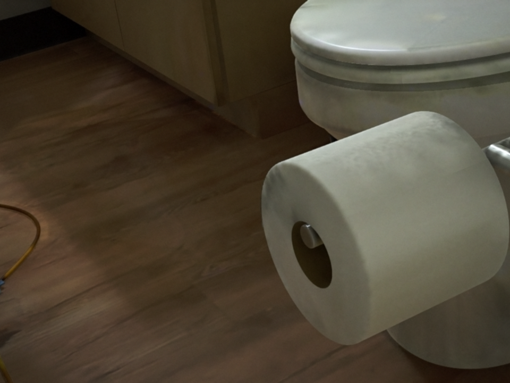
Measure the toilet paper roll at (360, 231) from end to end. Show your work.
Physical span ≈ 15.3 cm
Opposite edges: (277, 272), (493, 168)
Span in the image = √((493 − 277)² + (272 − 168)²) = 240 px
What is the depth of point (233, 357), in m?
1.267
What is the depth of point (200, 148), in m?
1.871
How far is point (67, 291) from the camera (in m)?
1.466
